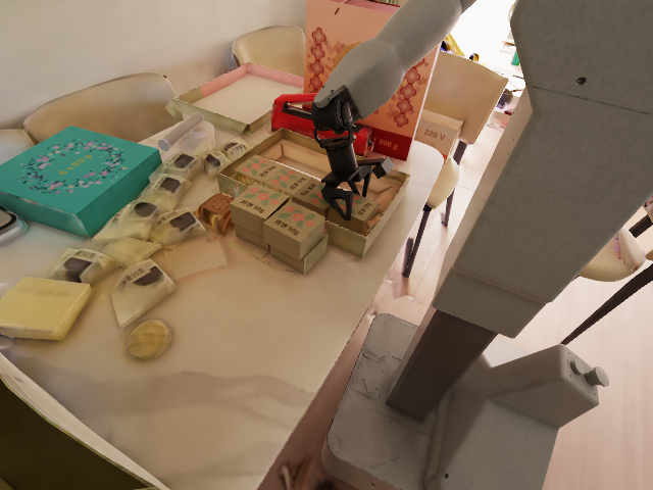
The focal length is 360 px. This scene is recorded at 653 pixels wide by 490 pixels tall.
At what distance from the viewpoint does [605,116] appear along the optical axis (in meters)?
0.37

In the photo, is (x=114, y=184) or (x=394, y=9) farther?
(x=394, y=9)

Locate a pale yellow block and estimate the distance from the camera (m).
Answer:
(21, 315), 0.586 m

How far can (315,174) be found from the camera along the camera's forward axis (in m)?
0.98

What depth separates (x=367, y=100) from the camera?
70.3 cm

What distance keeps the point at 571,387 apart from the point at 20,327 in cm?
100.1

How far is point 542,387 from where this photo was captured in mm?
754

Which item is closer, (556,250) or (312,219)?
(556,250)

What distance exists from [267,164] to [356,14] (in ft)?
1.38

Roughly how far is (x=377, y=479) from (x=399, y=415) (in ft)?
0.57

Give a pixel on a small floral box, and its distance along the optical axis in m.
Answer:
(288, 223), 0.692 m

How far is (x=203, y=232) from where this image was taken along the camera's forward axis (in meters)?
0.78

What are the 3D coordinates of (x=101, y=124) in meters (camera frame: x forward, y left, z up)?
(1.082, 0.678, 0.364)

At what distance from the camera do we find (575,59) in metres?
0.35

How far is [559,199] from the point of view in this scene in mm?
443

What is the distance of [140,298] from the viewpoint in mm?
639

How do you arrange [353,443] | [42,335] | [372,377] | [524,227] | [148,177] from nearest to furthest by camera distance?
[524,227], [42,335], [148,177], [353,443], [372,377]

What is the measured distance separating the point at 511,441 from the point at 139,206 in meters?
1.00

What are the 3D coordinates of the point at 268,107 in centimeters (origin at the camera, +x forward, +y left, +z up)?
(123.2, 19.8, 47.1)
